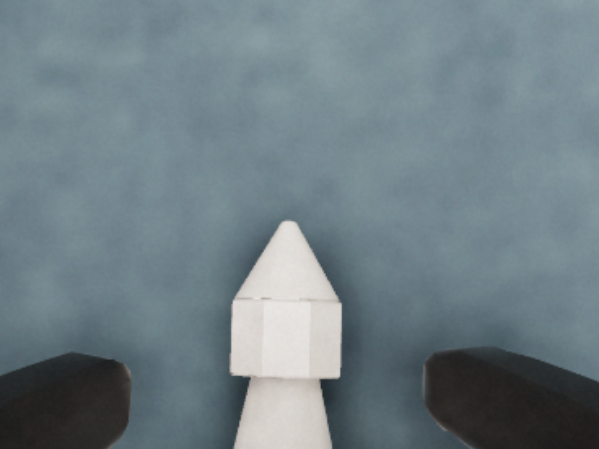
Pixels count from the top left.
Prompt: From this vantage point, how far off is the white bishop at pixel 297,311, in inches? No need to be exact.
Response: 6 in

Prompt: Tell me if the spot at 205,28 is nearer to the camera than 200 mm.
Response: Yes

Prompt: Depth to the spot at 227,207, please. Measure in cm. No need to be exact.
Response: 17 cm

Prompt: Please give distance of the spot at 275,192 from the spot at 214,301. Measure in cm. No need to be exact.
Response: 2 cm

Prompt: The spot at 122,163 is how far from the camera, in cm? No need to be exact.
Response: 16 cm

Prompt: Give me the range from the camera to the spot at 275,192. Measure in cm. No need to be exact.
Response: 17 cm

